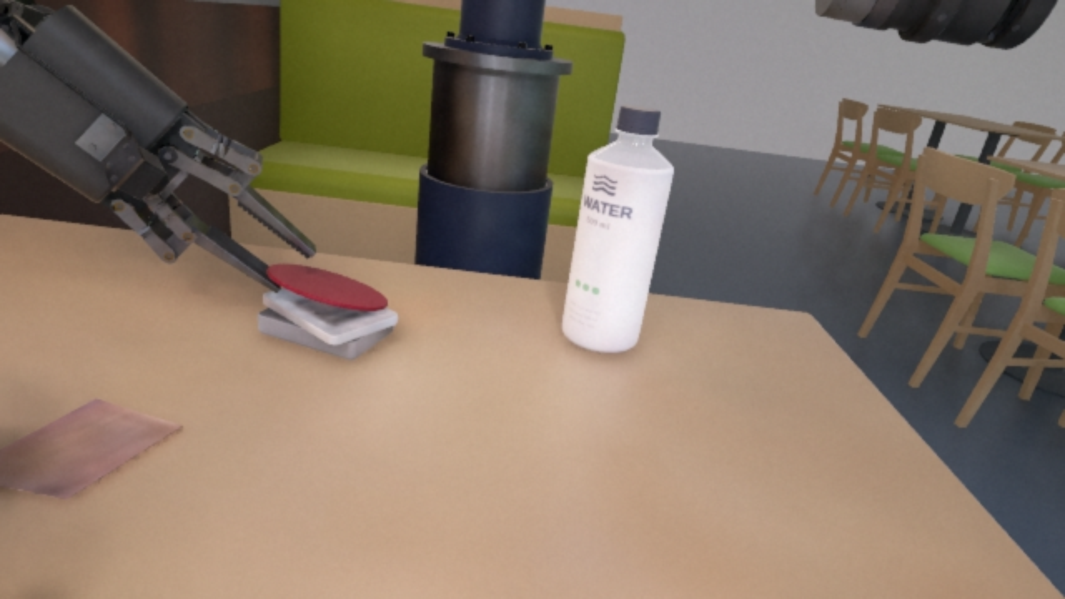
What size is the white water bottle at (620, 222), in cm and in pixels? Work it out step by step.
True span ~ 17.2 cm
Edge pixels: (600, 352), (635, 135)
Span in pixels = sqrt((635 - 600)**2 + (352 - 135)**2) = 220 px
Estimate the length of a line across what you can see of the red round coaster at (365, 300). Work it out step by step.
True span ~ 9.1 cm
Edge pixels: (266, 270), (387, 304)
Span in pixels = sqrt((387 - 266)**2 + (304 - 270)**2) = 126 px
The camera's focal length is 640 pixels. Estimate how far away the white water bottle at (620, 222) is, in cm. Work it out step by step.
Depth = focal length * true span / span in pixels = 640 * 17.2 / 220 = 50.0 cm
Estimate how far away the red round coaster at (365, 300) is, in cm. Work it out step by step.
Depth = focal length * true span / span in pixels = 640 * 9.1 / 126 = 46.2 cm
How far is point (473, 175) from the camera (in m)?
0.780
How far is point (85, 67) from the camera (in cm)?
38.1
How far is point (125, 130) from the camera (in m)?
0.396
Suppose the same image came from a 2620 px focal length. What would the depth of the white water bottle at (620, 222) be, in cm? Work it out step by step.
Depth = focal length * true span / span in pixels = 2620 * 17.2 / 220 = 204.8 cm
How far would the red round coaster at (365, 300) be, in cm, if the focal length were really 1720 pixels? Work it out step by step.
Depth = focal length * true span / span in pixels = 1720 * 9.1 / 126 = 124.2 cm
